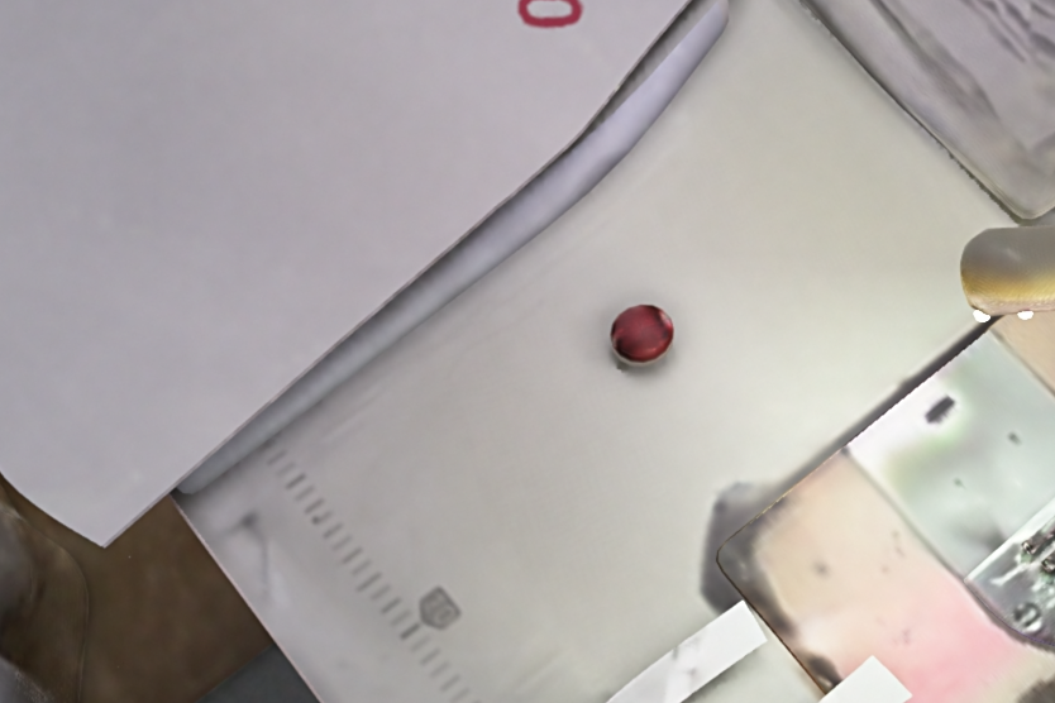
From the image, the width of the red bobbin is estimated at 2.0 cm.
